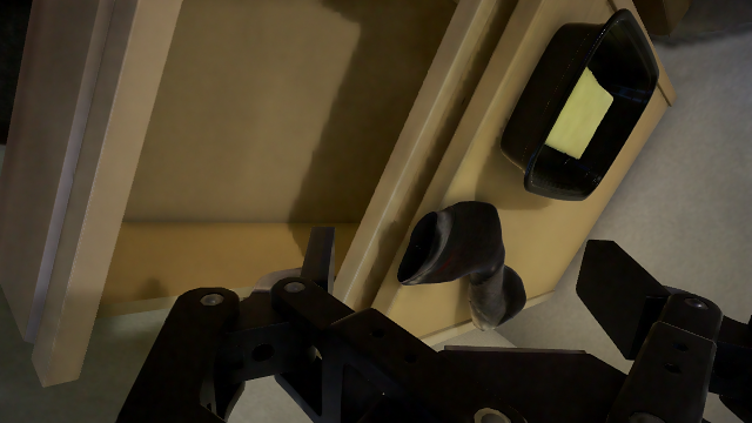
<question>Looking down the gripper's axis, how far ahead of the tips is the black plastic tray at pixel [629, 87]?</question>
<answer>34.2 cm</answer>
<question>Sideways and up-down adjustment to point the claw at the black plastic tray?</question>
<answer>right by 24.2 cm, up by 1.5 cm</answer>
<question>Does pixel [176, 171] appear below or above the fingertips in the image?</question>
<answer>above</answer>
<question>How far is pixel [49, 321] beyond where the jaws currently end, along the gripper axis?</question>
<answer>7.2 cm</answer>
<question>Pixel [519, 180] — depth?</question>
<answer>46.4 cm</answer>
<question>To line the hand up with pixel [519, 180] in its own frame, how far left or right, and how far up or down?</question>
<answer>right by 11.9 cm, down by 6.9 cm</answer>
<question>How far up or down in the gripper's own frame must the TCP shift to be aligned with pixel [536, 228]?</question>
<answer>down by 16.2 cm</answer>
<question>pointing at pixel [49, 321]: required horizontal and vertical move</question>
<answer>left by 21.8 cm, down by 8.4 cm</answer>
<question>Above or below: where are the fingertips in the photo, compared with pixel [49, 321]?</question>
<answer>above</answer>
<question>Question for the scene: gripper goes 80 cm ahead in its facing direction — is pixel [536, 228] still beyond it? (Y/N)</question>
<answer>N</answer>
